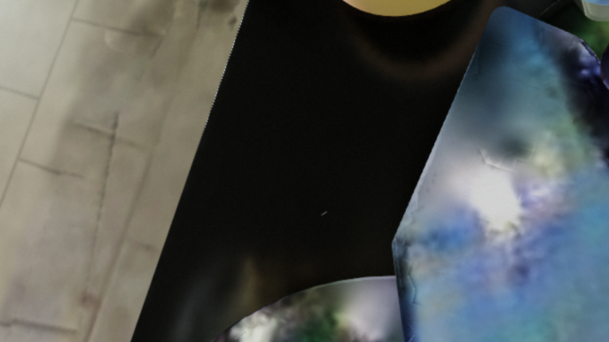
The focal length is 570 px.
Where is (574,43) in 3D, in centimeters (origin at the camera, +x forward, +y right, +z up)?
(17.8, 8.5, 4.0)

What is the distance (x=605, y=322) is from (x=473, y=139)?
65 millimetres

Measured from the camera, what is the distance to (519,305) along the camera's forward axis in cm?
16.3

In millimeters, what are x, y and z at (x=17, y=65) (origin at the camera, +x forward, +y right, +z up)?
(1285, -620, 228)

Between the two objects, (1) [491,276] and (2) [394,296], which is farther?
(2) [394,296]

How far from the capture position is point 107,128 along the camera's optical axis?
46.37 inches

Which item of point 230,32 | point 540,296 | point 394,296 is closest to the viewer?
point 540,296

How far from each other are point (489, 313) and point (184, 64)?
1059mm

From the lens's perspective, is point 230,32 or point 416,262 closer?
point 416,262

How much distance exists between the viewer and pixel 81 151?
1.186m

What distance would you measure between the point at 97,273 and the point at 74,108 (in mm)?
348

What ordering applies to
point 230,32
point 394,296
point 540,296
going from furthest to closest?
point 230,32
point 394,296
point 540,296

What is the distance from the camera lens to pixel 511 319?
16.2cm

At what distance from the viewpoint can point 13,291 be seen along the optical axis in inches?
46.00

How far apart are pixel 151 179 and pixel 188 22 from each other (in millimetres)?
322

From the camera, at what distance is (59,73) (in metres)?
1.244

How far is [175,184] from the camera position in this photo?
1103mm

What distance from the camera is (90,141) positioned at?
1.184m

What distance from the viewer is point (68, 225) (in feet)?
3.805

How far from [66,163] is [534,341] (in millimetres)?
1172

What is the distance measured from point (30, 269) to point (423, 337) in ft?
3.819

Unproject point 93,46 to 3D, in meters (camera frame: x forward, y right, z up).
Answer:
(1.231, -0.438, 0.258)
